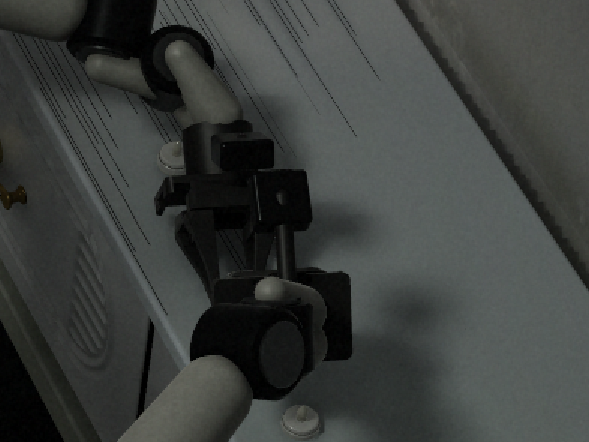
From the lens, the knobbed off-white disc at pixel column 294, row 417 is about 2.56 metres away.
From the lens, the point at column 191, row 238 is about 2.65 metres away.
From the lens, the point at column 236, row 310 is about 2.32 metres away.
From the lens, the point at column 258, row 155 is about 2.56 metres away.
From the lens, the point at column 66, row 348 is about 2.96 metres away.
From the lens, the point at column 53, row 307 is about 2.97 metres away.
Judging by eye, the point at column 258, row 390 is 2.30 metres from the camera.
The distance of the knobbed off-white disc at pixel column 294, row 417 from the point at column 227, row 424 is about 0.29 metres.
